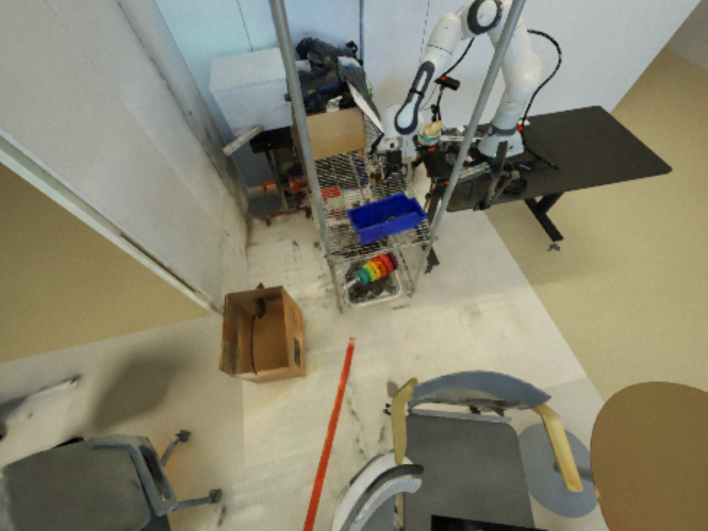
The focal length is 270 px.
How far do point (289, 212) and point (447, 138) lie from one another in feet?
4.16

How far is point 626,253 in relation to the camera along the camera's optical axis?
204.4 cm

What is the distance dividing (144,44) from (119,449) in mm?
1758

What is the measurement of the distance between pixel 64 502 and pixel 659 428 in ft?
6.02

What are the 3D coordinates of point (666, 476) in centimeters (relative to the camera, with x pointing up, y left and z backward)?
(-62.6, -92.4, -80.8)

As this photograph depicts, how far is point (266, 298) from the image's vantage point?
60.60 inches

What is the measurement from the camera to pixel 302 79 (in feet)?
4.96

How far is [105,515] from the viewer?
2.720 ft

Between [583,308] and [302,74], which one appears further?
[583,308]

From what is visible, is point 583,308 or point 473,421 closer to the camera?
point 473,421

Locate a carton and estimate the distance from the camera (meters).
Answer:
[269,356], 1.582 meters

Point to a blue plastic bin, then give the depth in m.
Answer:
(373, 215), 1.307 m

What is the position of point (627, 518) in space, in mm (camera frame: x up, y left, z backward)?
(-715, -768, -764)

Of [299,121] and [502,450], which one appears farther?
[502,450]

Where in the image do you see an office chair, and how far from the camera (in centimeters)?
(118, 528), 83.5 centimeters

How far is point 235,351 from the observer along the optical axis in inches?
55.72

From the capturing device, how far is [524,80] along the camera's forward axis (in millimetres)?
1081

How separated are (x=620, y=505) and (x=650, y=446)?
213 mm

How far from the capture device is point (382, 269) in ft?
5.35

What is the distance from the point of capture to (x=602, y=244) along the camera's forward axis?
2088mm
